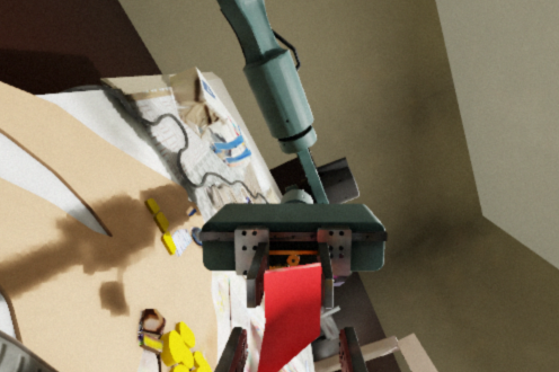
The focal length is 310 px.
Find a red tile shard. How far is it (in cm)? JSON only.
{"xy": [291, 328], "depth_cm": 18.0}
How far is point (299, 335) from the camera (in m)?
0.181
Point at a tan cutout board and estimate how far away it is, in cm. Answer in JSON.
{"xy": [47, 273], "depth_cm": 21.1}
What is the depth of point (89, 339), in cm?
21.9
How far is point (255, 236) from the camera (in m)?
0.242
